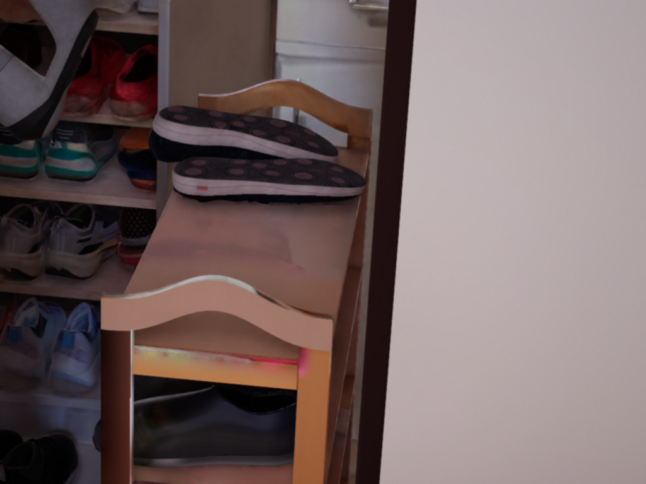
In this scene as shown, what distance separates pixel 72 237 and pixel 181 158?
748mm

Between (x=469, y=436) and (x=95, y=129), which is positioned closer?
(x=469, y=436)

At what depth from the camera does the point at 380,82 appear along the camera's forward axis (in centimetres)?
281.5

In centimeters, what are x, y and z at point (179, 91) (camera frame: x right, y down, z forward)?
(-21.1, -22.2, 253.8)

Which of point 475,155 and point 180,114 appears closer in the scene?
point 475,155

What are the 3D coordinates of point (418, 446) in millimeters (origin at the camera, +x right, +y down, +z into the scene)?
(90, 192, 1615)

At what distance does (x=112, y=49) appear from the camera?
2.981 meters

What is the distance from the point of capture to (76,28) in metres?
2.517

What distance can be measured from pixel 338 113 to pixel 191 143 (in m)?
0.239

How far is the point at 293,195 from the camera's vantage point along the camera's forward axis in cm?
224.9

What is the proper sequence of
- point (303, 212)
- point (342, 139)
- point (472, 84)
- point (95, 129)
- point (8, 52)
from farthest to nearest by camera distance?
point (95, 129)
point (342, 139)
point (8, 52)
point (303, 212)
point (472, 84)

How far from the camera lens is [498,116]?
147.8 cm

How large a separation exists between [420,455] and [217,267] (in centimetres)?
54.4

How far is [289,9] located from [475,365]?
131.6 centimetres

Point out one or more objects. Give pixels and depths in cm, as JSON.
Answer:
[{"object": "upturned shoe", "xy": [313, 177], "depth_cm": 225.8}]

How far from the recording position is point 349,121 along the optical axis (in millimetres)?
2465

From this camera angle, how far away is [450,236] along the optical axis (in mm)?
1527

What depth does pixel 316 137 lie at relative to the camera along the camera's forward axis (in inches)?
94.62
